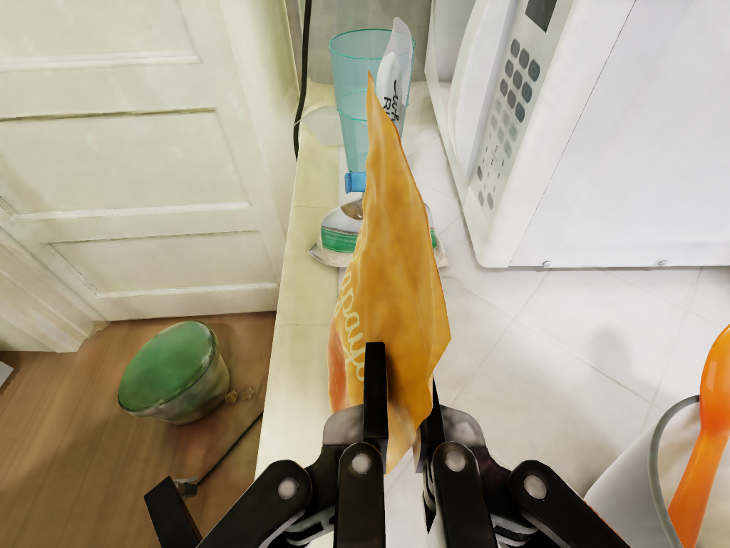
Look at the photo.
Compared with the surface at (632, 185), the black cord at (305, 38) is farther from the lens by 222 millimeters.
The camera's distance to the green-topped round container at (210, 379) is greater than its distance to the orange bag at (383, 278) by 934 millimeters.
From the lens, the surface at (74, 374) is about 1240 millimeters away.
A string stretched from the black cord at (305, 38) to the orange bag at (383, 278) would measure 465 millimeters.
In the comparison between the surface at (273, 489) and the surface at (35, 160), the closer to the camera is the surface at (273, 489).
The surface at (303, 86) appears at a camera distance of 502 millimeters.
